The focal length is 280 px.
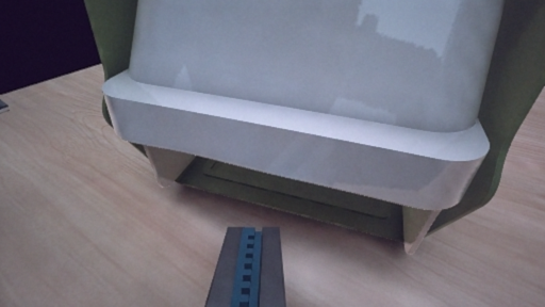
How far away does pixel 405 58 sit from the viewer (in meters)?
0.081

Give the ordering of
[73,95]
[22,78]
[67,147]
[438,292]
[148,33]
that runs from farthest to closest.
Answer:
[22,78]
[73,95]
[67,147]
[438,292]
[148,33]

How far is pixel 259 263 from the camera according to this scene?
76mm

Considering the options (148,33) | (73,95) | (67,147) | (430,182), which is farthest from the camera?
(73,95)

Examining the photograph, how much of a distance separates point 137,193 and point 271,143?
12.5 centimetres

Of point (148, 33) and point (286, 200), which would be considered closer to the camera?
point (148, 33)

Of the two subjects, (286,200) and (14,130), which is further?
(14,130)

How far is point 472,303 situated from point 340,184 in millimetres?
95

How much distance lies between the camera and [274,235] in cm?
8.7

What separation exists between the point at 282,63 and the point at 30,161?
0.210 m

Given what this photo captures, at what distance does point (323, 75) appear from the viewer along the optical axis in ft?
0.287

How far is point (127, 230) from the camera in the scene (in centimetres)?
15.1

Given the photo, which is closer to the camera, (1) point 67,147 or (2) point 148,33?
(2) point 148,33

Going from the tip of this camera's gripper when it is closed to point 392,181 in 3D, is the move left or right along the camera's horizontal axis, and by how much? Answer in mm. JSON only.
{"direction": "right", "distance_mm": 41}

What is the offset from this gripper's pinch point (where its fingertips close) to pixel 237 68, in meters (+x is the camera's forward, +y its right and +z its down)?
(0.000, -0.006, -0.064)

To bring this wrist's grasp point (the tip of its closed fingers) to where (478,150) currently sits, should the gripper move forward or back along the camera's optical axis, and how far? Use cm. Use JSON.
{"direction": "back", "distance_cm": 2.0}

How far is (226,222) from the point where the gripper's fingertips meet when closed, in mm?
65

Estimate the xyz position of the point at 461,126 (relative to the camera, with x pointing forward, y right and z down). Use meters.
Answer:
(0.081, 0.055, -0.008)

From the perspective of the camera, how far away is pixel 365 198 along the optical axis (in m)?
0.165

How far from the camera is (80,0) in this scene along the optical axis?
1.130m

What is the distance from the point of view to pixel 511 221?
15.7 cm

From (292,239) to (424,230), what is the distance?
0.064 m

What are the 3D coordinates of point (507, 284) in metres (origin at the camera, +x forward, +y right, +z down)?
(0.129, 0.109, 0.061)

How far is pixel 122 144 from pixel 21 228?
0.082 m

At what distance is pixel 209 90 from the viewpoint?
9.8 centimetres

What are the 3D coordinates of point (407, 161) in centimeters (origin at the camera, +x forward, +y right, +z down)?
(7.4, 3.6, 0.2)

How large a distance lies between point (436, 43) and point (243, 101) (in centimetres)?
6.0
